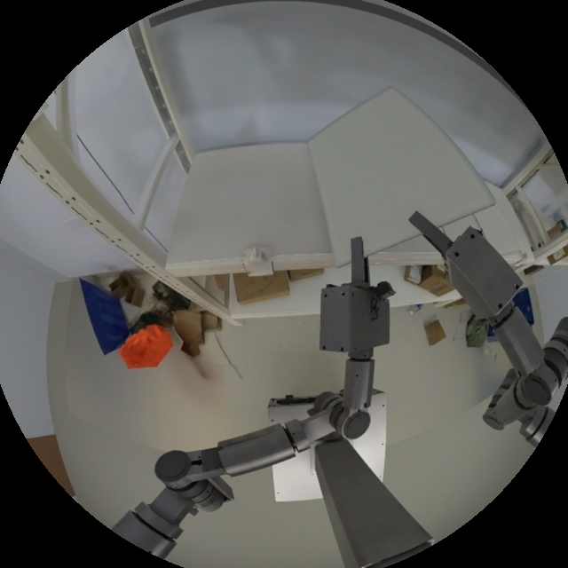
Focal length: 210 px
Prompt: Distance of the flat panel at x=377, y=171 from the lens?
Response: about 31.5 cm

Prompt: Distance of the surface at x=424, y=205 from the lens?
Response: about 24.8 cm

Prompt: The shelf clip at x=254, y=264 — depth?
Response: about 39.3 cm

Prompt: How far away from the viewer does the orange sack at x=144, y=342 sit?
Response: about 96.4 cm

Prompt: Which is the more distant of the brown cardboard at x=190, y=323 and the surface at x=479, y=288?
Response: the brown cardboard at x=190, y=323

